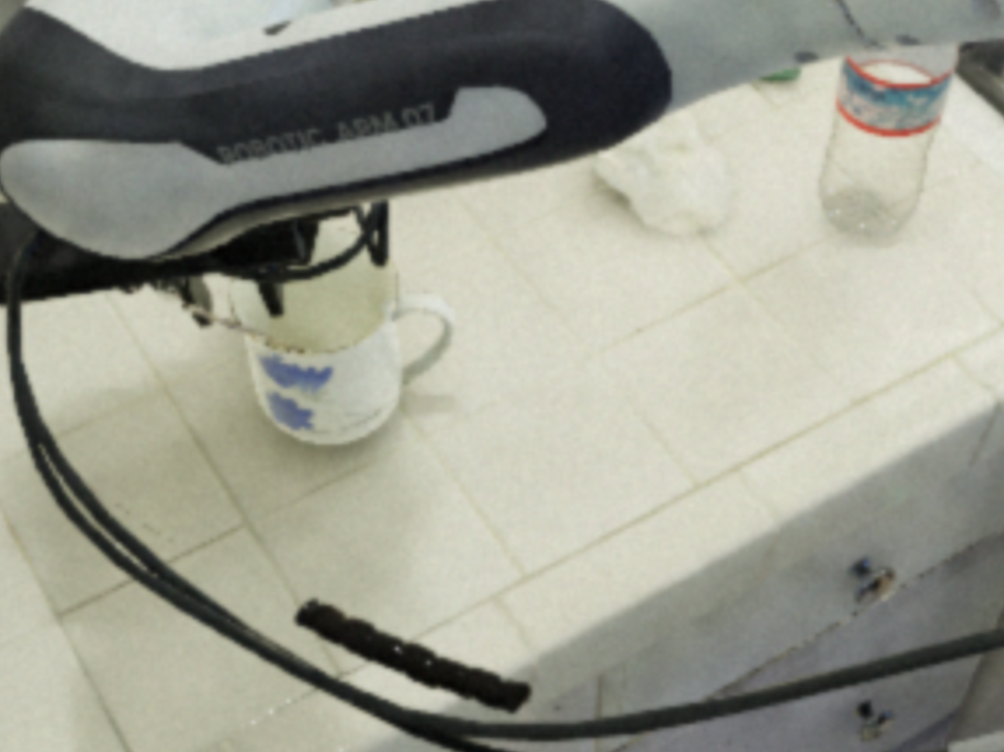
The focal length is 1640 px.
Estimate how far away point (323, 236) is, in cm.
89.9
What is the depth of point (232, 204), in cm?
54.1
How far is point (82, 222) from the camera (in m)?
0.556
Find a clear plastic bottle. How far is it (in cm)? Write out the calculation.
Location: (876, 197)
Opposite edges: (833, 125), (931, 143)
Span in the image = sqrt((931 - 833)^2 + (143 - 125)^2) = 100 px
Physical span ≈ 5.7 cm
Depth = focal length * physical span / span in the image = 1640 * 5.7 / 100 = 93.5 cm
